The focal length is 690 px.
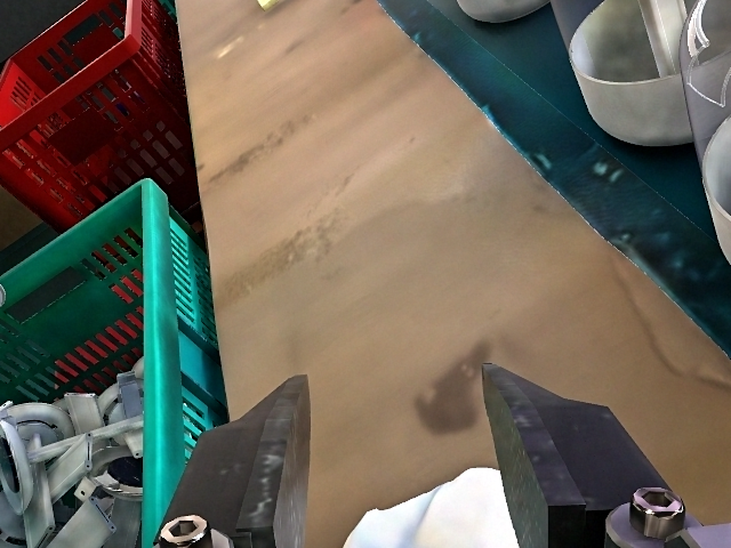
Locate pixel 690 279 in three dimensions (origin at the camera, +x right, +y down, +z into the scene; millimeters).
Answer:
(238, 4, 506)

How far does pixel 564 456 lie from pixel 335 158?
0.803 m

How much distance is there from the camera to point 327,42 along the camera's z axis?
112.3 cm

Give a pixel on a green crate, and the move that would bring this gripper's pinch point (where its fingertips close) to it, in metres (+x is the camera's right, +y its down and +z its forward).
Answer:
(173, 335), offset (-0.198, 0.039, 0.552)

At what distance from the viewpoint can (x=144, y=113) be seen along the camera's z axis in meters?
1.575

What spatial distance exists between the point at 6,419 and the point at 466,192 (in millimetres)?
662

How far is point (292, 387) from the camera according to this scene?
0.124 m

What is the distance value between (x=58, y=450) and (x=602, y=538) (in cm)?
97.0

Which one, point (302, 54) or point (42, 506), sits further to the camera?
point (302, 54)

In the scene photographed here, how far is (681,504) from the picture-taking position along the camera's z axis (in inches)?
2.73

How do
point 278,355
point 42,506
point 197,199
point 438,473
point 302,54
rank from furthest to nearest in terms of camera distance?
point 197,199 → point 302,54 → point 42,506 → point 278,355 → point 438,473

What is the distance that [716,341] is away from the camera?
0.465m

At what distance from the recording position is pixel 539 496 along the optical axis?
83mm

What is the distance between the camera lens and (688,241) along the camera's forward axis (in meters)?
0.528

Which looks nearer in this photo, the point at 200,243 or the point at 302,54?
the point at 200,243

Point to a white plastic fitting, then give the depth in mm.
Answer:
(86, 525), 832 mm

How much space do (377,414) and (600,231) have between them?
0.792 ft

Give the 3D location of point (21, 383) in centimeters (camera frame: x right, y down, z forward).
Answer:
(-53.1, 16.8, 106.3)

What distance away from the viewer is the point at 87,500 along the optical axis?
83.2cm
